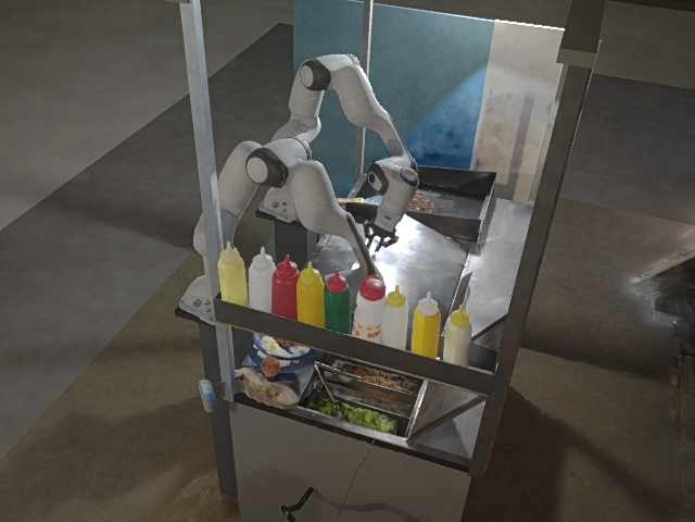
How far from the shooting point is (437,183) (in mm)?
2956

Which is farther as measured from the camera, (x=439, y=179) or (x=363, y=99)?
(x=439, y=179)

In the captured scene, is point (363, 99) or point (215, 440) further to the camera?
point (215, 440)

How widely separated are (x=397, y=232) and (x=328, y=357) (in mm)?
585

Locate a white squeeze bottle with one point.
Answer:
(391, 315)

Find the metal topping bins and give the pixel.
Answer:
(402,433)

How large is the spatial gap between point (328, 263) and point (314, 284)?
0.91 metres

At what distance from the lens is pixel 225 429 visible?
8.453 feet

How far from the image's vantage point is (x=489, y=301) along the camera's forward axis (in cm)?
237.5

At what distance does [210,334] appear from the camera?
7.485ft

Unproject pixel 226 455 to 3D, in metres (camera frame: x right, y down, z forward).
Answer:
(-0.472, 0.756, 2.679)

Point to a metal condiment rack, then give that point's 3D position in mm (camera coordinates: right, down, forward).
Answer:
[350,351], at (7, 219, 1657)

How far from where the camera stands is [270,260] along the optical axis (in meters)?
1.64

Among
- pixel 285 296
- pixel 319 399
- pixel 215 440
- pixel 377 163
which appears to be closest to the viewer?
pixel 285 296

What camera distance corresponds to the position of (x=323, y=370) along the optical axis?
2141 millimetres

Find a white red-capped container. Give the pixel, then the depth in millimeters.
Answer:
(373, 326), 1593 millimeters

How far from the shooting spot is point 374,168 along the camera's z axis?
2192 mm

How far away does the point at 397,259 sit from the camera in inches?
95.12

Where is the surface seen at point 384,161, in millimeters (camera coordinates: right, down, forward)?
(120, -319, 2207)

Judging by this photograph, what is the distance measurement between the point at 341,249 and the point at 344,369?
561 mm

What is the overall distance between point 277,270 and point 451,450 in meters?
0.72
